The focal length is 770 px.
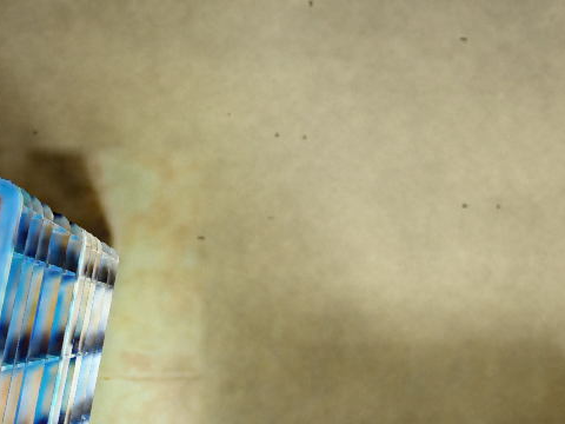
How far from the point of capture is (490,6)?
140.1 cm

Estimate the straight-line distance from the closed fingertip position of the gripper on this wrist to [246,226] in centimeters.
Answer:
121.2

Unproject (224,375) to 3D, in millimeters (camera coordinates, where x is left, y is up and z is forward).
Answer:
(97, -271, 1276)

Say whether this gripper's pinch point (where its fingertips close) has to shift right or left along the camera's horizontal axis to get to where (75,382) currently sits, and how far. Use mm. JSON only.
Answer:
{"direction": "left", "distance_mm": 272}

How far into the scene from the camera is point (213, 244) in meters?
1.308

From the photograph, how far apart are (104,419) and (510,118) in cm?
86.7

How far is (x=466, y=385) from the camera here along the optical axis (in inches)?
51.08

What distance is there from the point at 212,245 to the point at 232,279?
67 mm

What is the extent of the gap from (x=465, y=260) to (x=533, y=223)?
0.138 meters

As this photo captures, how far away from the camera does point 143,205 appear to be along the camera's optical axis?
51.60 inches

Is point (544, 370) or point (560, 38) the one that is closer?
point (544, 370)

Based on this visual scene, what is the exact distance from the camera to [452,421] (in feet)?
4.224

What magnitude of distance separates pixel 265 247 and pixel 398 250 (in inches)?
8.97

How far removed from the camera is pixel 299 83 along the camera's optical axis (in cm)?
135.9

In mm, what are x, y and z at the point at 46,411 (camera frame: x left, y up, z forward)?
(273, -231, 882)

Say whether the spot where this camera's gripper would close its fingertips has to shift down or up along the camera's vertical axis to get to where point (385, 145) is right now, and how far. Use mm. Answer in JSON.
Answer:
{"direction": "up", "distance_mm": 121}

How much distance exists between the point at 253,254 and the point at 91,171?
31.4 centimetres

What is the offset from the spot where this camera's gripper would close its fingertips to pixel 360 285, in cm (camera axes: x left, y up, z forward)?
(-13.8, -12.0, 120.7)

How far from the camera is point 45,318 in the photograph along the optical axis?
827 millimetres

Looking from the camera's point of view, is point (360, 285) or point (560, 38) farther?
point (560, 38)

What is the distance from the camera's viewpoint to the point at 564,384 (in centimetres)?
130.7

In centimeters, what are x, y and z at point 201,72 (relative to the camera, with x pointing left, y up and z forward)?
(14.2, 24.6, 135.2)

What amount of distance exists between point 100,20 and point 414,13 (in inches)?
22.11

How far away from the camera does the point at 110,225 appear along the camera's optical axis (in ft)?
4.272

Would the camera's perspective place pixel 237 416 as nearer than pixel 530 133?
Yes
